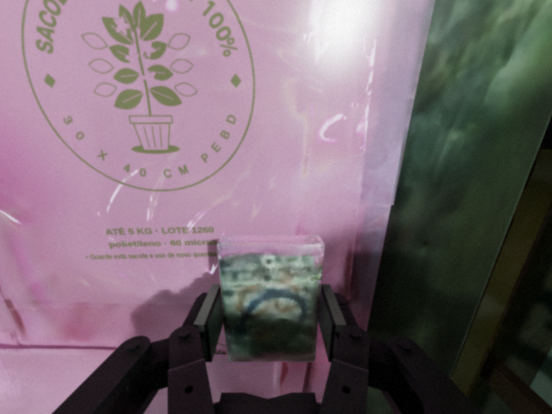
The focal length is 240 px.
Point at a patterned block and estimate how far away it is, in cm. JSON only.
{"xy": [251, 278], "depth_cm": 12.8}
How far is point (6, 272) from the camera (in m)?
0.21
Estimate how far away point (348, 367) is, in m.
0.08
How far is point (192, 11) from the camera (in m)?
0.15
